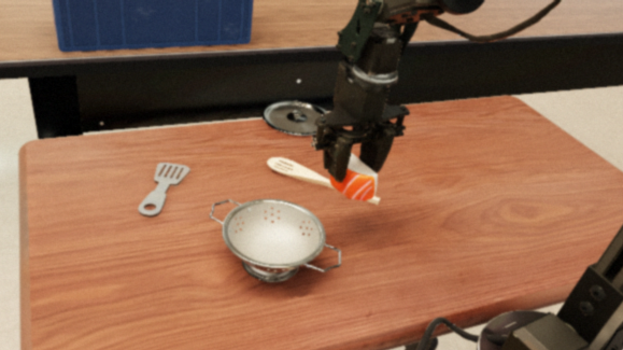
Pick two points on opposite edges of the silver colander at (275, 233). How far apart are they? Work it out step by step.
Physical size ≈ 8.4 cm
Opposite edges: (275, 199), (275, 281)
Size in the image = 281 - 199 = 82 px
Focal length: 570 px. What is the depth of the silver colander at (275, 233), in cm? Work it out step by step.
Distance from the camera = focal length × physical size / size in the image = 570 × 8.4 / 82 = 58.4 cm
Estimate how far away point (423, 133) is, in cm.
80.6
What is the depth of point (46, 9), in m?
0.773
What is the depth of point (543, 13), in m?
0.349
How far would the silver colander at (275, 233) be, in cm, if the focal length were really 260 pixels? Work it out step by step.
Distance from the camera = focal length × physical size / size in the image = 260 × 8.4 / 82 = 26.6 cm
